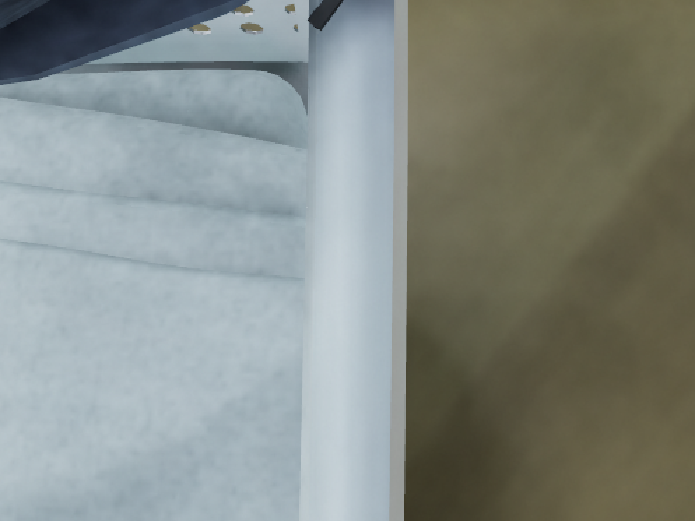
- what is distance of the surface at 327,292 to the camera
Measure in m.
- Roughly 0.111 m from the viewpoint.
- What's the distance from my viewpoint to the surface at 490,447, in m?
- About 0.390 m from the camera.
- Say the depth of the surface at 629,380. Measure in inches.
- 15.3 in or so.
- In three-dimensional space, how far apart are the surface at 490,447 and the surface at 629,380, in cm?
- Somewhere around 5.3 cm.
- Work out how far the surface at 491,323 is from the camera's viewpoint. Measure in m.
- About 0.398 m.
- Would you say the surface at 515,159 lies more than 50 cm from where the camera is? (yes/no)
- No.
